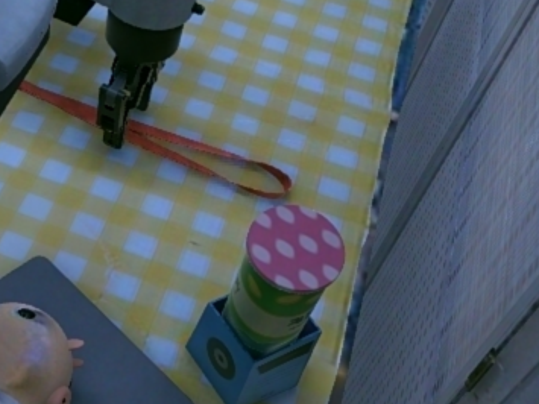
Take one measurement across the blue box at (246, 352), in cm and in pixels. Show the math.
Physical size: about 10.6 cm
Endpoints: (194, 328), (300, 378)
Apparent size = sqrt((300 - 194)^2 + (378 - 328)^2) = 117 px
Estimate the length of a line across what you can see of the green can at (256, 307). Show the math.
Physical size: about 6.3 cm
Endpoints: (229, 294), (302, 330)
Apparent size = sqrt((302 - 229)^2 + (330 - 294)^2) = 81 px
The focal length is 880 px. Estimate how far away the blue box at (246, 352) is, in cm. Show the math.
Distance from the camera = focal length * physical size / apparent size = 880 * 10.6 / 117 = 79.7 cm
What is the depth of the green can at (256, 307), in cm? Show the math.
Distance from the camera = focal length * physical size / apparent size = 880 * 6.3 / 81 = 68.4 cm
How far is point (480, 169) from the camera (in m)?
1.00
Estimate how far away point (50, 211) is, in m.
0.88
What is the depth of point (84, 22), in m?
1.08
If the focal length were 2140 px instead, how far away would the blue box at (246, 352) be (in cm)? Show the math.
Distance from the camera = focal length * physical size / apparent size = 2140 * 10.6 / 117 = 193.9 cm
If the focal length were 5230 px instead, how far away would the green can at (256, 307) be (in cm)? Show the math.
Distance from the camera = focal length * physical size / apparent size = 5230 * 6.3 / 81 = 406.8 cm
